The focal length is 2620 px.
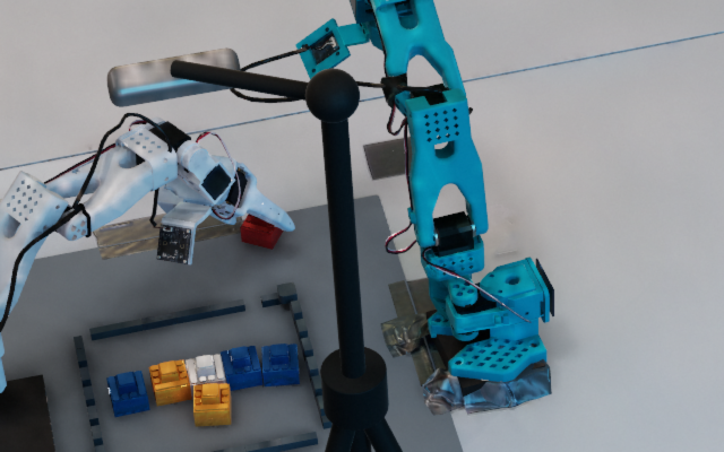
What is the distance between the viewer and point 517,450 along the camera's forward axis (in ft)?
7.481

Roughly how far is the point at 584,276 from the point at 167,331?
1.275 ft

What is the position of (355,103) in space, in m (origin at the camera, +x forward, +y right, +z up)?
(1.701, -0.004, 0.080)

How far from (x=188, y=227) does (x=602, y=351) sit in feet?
1.277

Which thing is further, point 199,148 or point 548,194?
point 548,194

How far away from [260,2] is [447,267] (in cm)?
55.1

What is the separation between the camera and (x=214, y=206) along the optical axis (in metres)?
2.391

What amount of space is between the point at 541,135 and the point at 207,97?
1.116ft

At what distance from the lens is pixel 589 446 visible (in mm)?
2279

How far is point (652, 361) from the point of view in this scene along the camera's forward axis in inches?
92.44

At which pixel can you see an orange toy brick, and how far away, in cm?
(172,389), 232.2 cm

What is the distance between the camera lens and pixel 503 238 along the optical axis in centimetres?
246.9

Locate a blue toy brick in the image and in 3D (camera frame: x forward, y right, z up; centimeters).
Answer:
[287, 359], at (233.2, -6.6, -11.9)

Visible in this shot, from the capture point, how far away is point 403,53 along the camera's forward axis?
2255 millimetres

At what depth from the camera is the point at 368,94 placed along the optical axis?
2627 mm

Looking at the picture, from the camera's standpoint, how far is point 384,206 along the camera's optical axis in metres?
2.510

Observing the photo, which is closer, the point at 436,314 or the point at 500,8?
the point at 436,314

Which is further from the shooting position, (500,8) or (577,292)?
(500,8)

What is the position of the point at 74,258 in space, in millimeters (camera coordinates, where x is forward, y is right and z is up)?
(2475, -272, -31)
